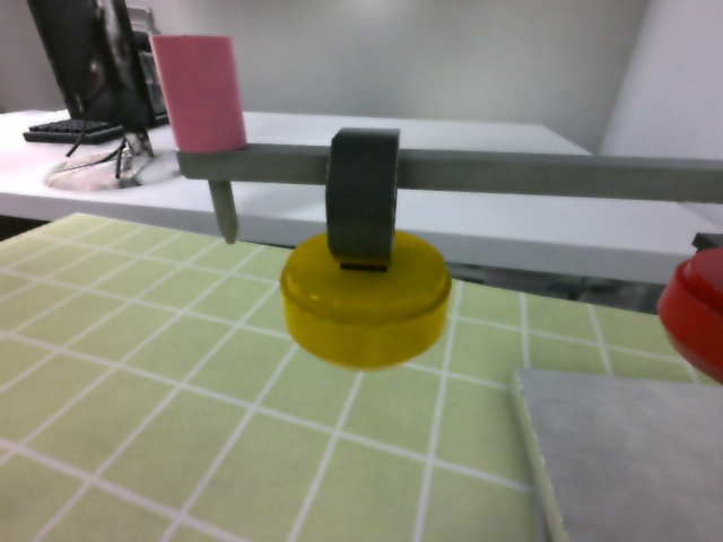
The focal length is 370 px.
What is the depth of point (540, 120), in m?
0.812
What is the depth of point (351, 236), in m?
0.079
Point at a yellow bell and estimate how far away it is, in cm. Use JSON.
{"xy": [385, 287], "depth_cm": 8.7}
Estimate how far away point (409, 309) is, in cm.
8.4
